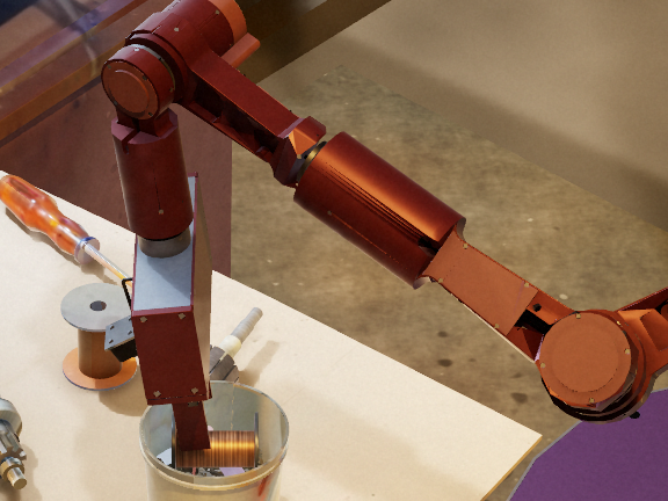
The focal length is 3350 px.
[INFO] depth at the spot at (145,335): 2.33 metres.
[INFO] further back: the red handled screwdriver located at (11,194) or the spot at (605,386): The red handled screwdriver located at (11,194).
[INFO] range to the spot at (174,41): 2.29 metres.
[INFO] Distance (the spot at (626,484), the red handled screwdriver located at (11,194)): 0.68 metres.
